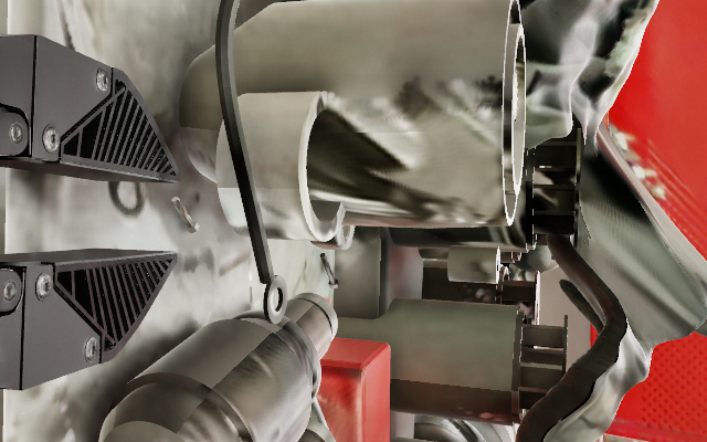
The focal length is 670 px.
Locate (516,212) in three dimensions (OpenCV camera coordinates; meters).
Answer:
(0.097, -0.005, 0.400)

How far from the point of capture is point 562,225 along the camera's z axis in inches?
16.86

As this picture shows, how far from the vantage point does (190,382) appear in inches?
8.25

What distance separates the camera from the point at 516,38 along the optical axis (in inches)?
8.84

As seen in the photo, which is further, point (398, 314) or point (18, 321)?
point (398, 314)

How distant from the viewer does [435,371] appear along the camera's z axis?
16.09 inches

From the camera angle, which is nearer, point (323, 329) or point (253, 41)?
point (253, 41)

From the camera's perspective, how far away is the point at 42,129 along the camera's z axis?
0.133 meters

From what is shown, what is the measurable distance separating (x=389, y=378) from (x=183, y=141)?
21.2 cm

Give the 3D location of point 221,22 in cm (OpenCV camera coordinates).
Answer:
(-3.6, -5.4, 18.2)

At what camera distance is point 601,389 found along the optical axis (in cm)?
35.8

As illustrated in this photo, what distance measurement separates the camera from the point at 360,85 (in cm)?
21.9

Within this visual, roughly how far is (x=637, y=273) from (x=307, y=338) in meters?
0.289

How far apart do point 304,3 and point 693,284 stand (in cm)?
33.8

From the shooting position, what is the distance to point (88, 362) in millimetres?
154

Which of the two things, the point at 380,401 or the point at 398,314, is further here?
the point at 398,314

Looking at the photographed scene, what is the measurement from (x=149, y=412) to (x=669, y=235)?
397 millimetres
